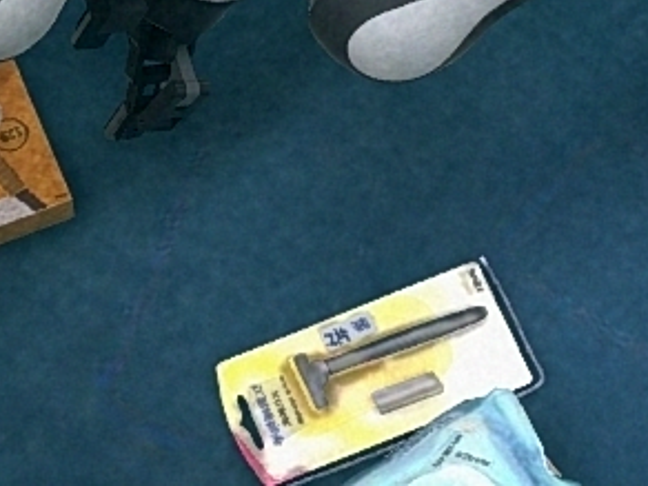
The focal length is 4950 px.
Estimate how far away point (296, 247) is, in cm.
320.8
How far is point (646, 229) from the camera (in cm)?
322.4
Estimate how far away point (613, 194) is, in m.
3.236
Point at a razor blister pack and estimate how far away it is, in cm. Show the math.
Location: (407, 369)
Endpoints: (231, 430), (503, 321)
Size in the image = √((503 - 231)² + (430 - 321)²) = 293 px
Real size ≈ 18.8 cm
Depth = focal length · real size / size in the image = 4950 · 18.8 / 293 = 317.6 cm
